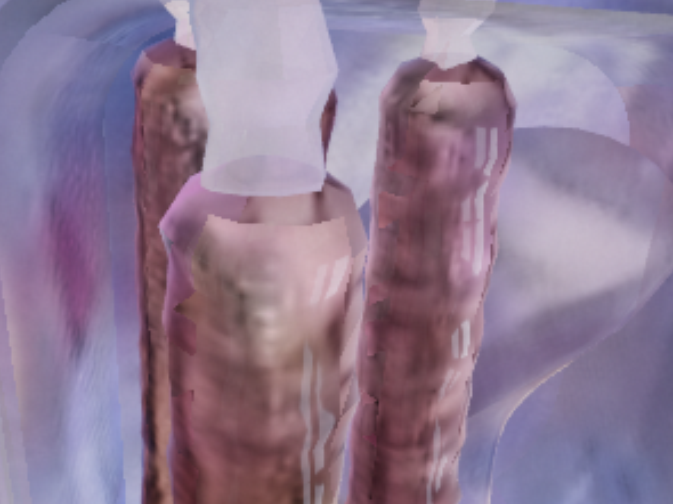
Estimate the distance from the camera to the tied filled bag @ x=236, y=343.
8.0 cm
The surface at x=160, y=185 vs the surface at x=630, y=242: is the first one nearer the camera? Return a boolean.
True
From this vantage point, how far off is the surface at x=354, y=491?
16.2 cm
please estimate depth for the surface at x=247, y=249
7.6 cm
